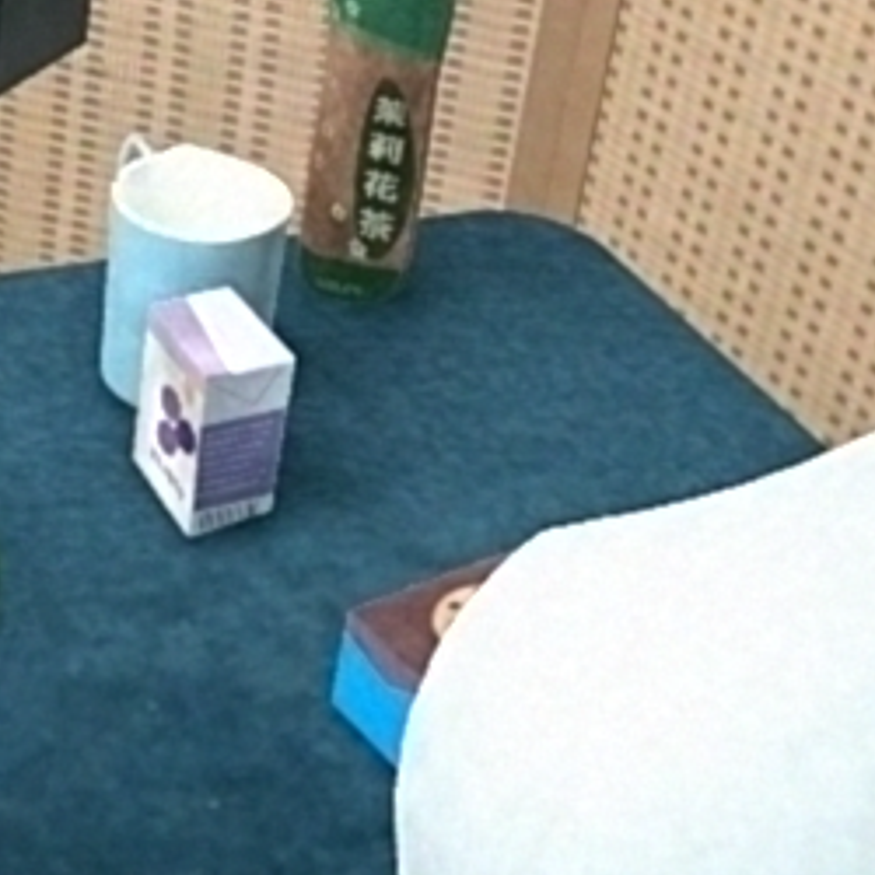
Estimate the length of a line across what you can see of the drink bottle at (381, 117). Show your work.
Real span ≈ 5.8 cm
Edges: (319, 107), (433, 127)
Span in pixels = √((433 - 319)² + (127 - 107)²) = 116 px
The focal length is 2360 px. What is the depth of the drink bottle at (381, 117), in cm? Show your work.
Depth = focal length · real span / span in pixels = 2360 · 5.8 / 116 = 118.0 cm
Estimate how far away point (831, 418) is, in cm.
143.9
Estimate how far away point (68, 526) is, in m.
1.030
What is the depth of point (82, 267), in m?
1.223
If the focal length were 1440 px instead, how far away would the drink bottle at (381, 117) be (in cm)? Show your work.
Depth = focal length · real span / span in pixels = 1440 · 5.8 / 116 = 72.0 cm
